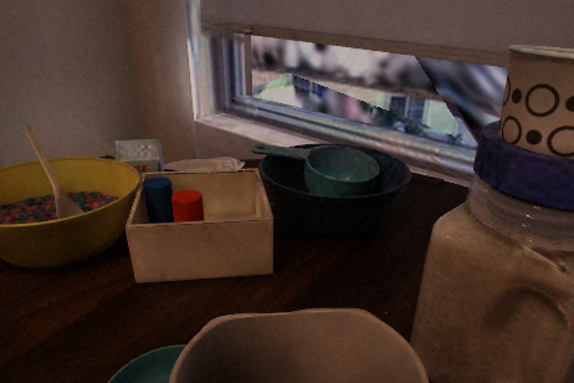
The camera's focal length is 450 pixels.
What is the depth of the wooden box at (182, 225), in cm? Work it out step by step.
Actual span ≈ 13.1 cm
Endpoints: (125, 229), (273, 219)
Span in the image = sqrt((273 - 125)^2 + (229 - 219)^2) = 148 px
Distance = focal length * actual span / span in the image = 450 * 13.1 / 148 = 39.8 cm
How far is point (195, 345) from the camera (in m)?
0.151
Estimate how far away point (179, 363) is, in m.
0.142
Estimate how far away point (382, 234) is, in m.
0.524
